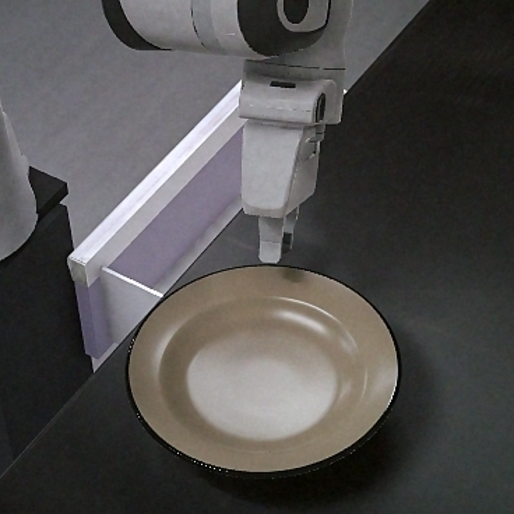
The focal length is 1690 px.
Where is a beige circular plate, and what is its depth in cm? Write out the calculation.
Pixel: (218, 351)
Edges: (124, 371), (401, 371)
Size in the image = 401 - 124 = 277 px
Real size ≈ 22.9 cm
Depth = focal length * real size / size in the image = 1690 * 22.9 / 277 = 139.7 cm
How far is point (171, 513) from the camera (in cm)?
136.8
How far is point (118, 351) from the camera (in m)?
1.490
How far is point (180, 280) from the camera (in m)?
1.545
